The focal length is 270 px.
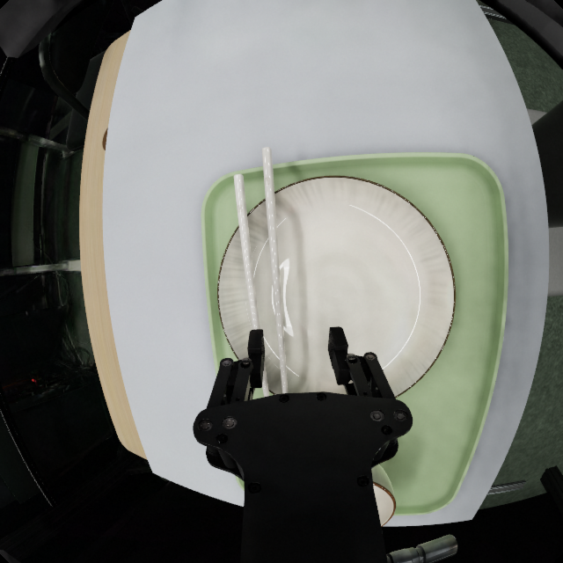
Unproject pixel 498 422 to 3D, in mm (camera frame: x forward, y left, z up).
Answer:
(182, -217, -141)

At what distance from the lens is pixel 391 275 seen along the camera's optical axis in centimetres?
19.4

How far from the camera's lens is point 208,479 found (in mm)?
301

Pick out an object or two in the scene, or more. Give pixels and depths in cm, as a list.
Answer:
- white chopstick (267,174): 18.2 cm

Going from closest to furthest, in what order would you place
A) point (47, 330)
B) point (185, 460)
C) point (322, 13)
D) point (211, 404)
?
point (211, 404)
point (322, 13)
point (185, 460)
point (47, 330)

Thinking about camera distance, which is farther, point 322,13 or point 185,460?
point 185,460

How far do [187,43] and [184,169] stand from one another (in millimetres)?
188

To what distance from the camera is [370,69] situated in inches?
7.25

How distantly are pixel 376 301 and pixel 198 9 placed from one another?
0.435 metres

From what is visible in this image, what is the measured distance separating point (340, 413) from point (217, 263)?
0.182 m

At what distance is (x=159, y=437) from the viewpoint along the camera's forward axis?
317mm

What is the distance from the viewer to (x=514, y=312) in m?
0.173

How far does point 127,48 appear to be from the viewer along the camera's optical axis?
26.7 centimetres

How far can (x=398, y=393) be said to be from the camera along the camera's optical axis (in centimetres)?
17.9

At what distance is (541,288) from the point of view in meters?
0.161

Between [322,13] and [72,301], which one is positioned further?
[72,301]

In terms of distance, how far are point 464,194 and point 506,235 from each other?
47mm

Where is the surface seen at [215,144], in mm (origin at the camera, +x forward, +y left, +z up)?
(238, 65, 135)
